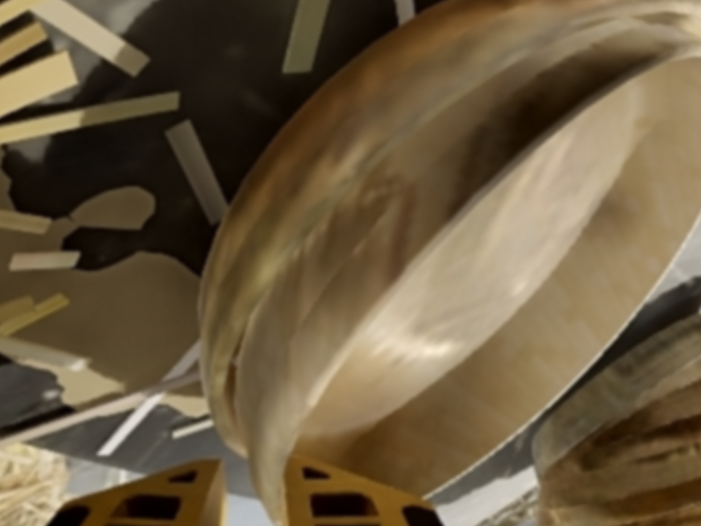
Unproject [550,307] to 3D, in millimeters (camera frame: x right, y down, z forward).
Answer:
(70, 15, 234)

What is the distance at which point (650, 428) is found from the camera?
36.1cm

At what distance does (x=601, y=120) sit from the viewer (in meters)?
0.17

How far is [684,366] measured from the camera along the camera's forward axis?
0.35 metres

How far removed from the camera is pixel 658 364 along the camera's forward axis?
1.183 feet

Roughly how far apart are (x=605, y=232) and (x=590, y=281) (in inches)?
0.72

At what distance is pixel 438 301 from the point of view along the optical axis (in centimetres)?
18.4

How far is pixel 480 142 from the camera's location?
101 millimetres

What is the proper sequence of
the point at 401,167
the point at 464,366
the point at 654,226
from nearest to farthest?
the point at 401,167, the point at 654,226, the point at 464,366

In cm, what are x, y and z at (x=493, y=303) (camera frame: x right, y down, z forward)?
(4.4, 1.2, 21.1)

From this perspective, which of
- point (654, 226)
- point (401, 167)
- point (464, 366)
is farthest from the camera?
point (464, 366)

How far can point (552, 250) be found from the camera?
0.21m

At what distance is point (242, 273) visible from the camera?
0.384ft

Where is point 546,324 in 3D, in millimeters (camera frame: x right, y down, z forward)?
(69, 21, 235)

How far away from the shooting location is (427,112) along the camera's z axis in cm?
10.1

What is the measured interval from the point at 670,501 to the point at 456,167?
0.33 meters

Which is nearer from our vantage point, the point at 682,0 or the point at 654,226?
the point at 682,0

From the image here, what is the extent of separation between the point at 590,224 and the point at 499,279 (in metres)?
0.04

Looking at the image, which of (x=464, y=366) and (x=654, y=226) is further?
(x=464, y=366)

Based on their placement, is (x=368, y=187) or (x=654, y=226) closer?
(x=368, y=187)

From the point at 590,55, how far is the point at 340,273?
2.14 inches

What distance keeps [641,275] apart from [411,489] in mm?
103

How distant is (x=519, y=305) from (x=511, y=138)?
5.38 inches
